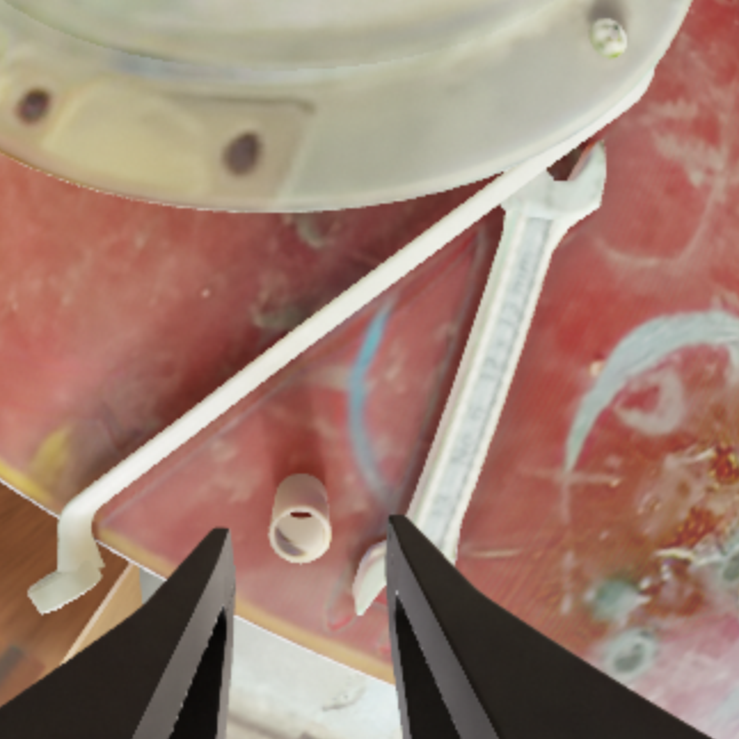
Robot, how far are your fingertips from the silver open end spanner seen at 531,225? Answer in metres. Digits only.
0.092
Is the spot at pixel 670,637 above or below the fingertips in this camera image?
below
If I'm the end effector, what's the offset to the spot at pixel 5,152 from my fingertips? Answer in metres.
0.052 to the left; 0.072 up; 0.018 forward
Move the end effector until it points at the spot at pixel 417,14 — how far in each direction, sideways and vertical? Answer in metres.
0.020 to the right; 0.092 up
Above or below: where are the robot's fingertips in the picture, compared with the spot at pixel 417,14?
below
